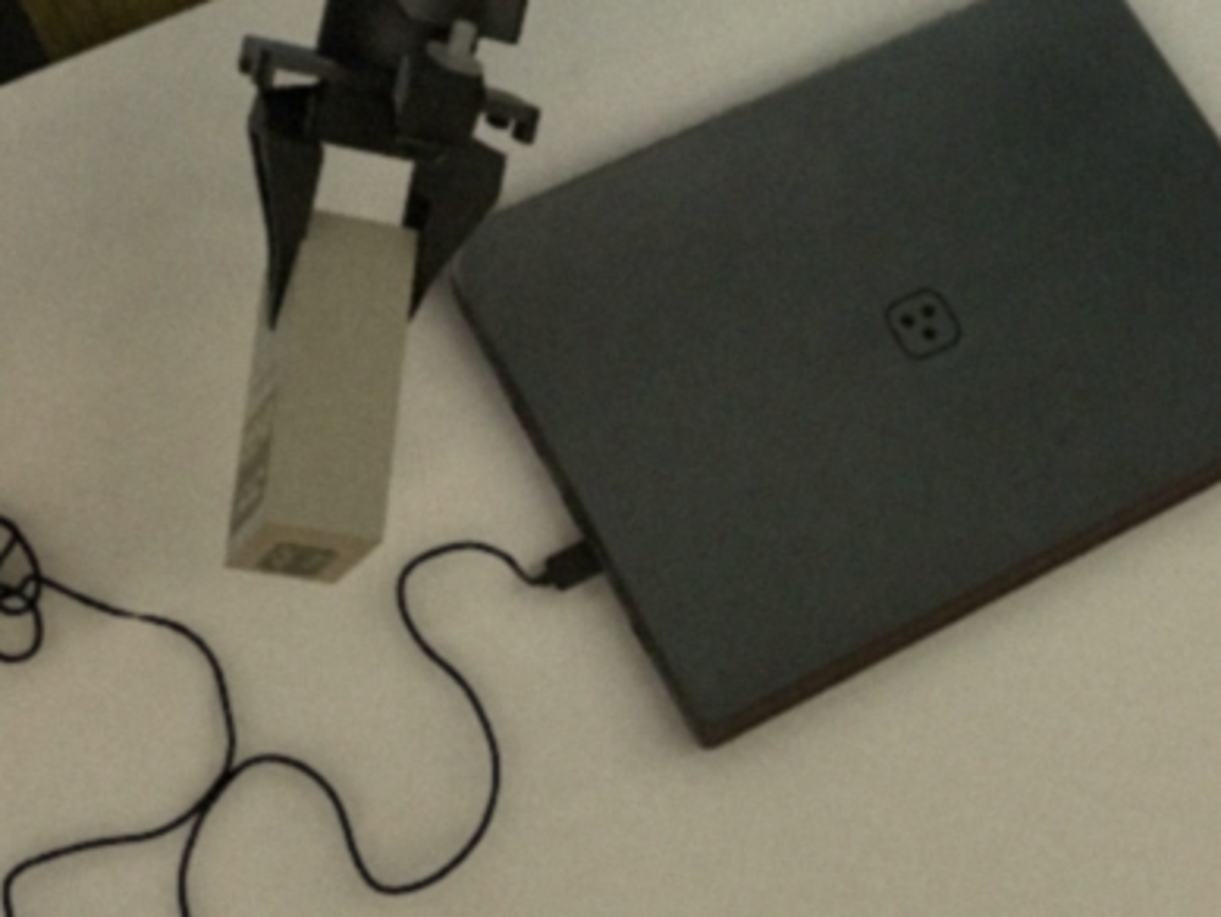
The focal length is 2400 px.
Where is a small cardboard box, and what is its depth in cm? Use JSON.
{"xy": [353, 271], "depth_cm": 84.9}
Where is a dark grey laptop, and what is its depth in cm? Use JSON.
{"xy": [732, 428], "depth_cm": 100.6}
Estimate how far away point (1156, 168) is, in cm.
108.0
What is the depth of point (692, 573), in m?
0.979
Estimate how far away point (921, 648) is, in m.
1.001
